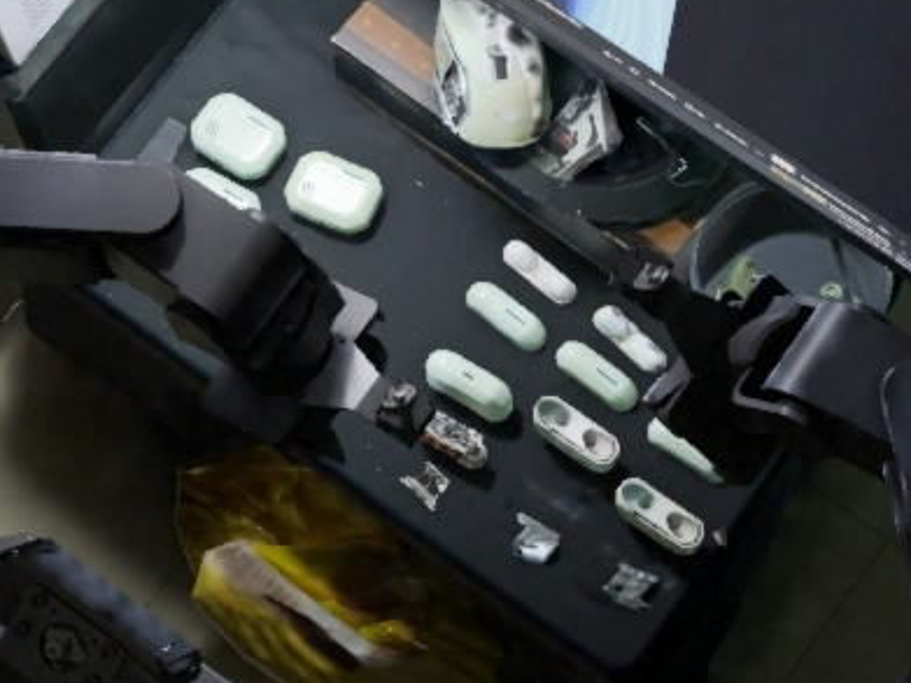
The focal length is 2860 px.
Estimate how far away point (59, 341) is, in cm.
209.7
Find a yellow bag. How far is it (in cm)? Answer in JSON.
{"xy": [329, 600], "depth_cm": 192.9}
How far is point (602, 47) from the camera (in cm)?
171.7
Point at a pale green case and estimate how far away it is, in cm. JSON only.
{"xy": [236, 131], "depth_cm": 187.8}
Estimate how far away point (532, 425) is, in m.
1.821
